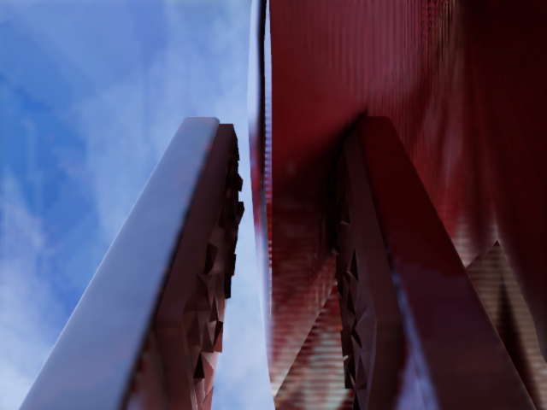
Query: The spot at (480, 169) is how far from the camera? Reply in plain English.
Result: I'd say 12.8 centimetres.
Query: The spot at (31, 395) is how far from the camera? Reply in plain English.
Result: I'd say 3.2 centimetres.
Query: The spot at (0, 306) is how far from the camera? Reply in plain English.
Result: I'd say 11.6 centimetres.
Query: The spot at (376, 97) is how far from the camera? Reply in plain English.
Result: I'd say 7.6 centimetres.
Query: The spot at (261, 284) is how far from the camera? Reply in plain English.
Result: I'd say 6.0 centimetres.
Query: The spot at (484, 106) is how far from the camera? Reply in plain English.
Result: I'd say 13.1 centimetres.
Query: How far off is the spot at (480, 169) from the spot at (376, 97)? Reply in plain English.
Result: Straight line: 6.4 centimetres.
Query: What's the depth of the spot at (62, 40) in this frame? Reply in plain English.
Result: Maybe 14.4 centimetres.
